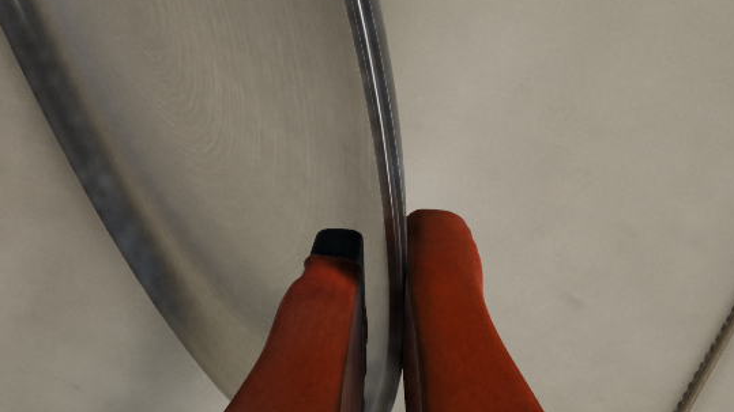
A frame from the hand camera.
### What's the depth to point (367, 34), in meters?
Approx. 0.077 metres

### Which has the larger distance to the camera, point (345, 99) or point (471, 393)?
Point (345, 99)

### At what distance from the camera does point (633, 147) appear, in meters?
Approx. 0.321 metres

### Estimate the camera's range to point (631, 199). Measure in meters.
Approx. 0.327 metres

